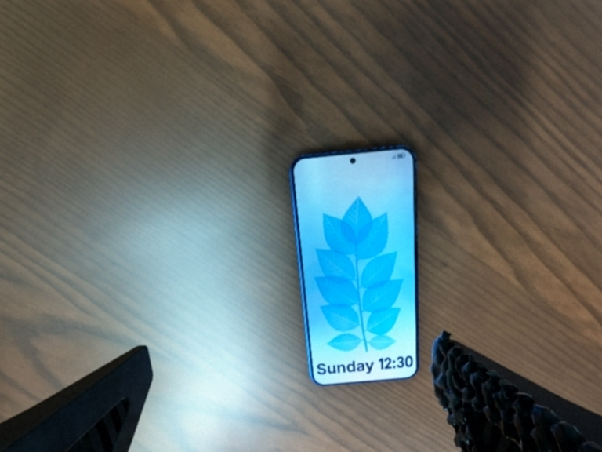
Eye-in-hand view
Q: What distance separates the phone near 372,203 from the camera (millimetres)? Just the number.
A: 169
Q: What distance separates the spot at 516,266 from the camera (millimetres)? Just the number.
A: 190
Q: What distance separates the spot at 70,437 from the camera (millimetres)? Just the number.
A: 59
